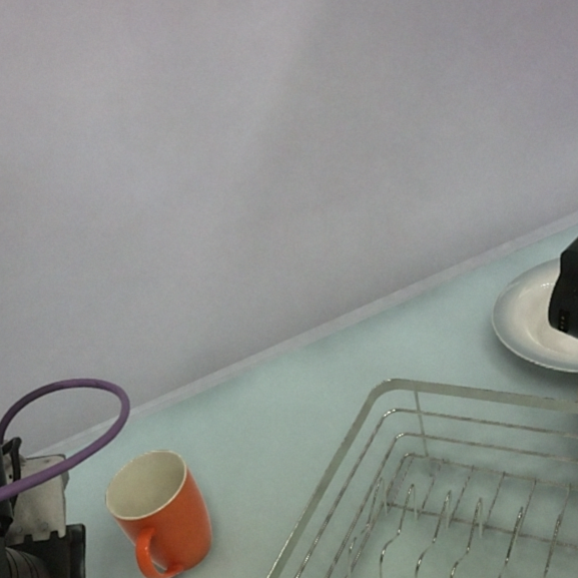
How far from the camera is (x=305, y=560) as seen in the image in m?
0.608

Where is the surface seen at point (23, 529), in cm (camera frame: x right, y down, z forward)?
(-21.1, 19.1, 59.2)

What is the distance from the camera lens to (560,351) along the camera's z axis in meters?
0.825

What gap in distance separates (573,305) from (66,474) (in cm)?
43.8

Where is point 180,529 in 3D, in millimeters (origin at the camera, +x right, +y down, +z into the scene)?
(-102, 226, 698)

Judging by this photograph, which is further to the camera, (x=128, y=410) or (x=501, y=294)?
(x=501, y=294)

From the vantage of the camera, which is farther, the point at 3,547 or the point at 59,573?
the point at 59,573

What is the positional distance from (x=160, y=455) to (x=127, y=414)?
24.3 cm

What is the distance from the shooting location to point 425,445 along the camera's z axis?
2.386ft

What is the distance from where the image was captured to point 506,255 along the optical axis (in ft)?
3.305

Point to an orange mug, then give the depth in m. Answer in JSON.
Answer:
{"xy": [162, 529], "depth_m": 0.688}

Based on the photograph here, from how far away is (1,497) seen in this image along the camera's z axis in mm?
414

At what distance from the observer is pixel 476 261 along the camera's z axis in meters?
1.005

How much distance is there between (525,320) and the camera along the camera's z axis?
851 millimetres

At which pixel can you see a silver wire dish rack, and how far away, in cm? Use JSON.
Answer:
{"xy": [426, 387], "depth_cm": 69.3}

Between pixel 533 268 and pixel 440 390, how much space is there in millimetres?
288

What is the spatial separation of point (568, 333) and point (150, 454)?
0.460 m

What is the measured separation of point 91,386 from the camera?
0.585 metres

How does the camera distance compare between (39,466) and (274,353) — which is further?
(274,353)
